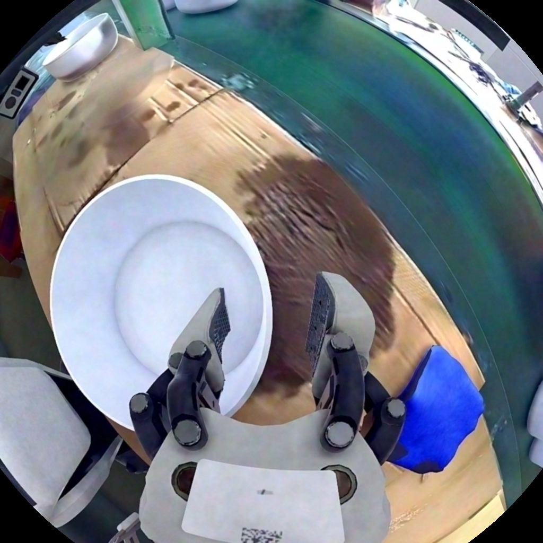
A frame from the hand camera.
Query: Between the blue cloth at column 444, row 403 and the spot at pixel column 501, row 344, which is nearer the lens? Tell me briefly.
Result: The nearer one is the blue cloth at column 444, row 403.
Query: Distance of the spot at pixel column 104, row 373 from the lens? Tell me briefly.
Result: That's 13.5 cm.
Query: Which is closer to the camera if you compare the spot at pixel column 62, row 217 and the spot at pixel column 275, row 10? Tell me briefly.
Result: The spot at pixel column 62, row 217 is nearer.
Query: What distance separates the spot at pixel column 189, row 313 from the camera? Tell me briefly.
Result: Close to 19.0 cm.
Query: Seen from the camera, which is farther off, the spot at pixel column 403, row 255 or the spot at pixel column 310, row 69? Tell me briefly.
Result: That's the spot at pixel column 310, row 69.
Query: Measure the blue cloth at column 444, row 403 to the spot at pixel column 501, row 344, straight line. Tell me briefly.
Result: 15.3 cm or so.
